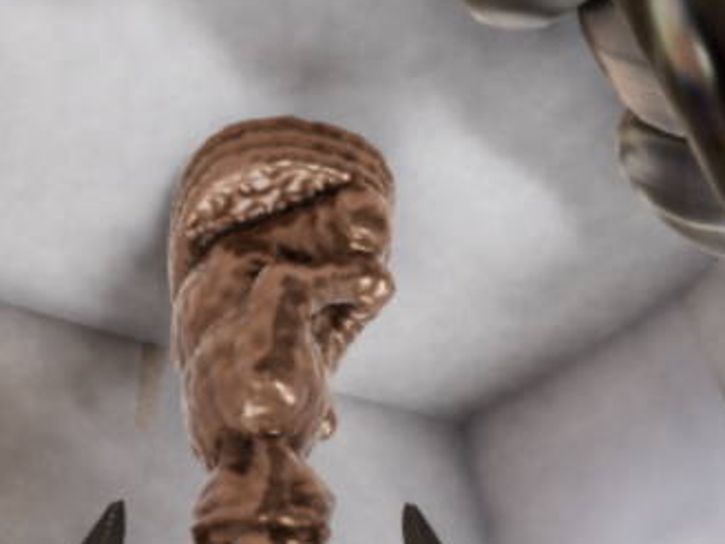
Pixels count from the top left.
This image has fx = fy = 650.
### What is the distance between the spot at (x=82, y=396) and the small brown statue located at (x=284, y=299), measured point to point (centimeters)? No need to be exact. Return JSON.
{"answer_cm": 8}

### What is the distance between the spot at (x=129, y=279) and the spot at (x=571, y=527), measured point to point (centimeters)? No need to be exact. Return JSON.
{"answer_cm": 14}

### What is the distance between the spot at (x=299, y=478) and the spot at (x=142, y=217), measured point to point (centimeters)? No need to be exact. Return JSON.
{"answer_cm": 7}

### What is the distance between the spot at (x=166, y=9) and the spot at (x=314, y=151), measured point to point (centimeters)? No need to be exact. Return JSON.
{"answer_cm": 4}

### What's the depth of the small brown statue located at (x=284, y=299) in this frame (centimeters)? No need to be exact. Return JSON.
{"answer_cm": 10}

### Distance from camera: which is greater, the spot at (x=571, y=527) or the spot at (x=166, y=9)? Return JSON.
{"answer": "spot at (x=571, y=527)"}

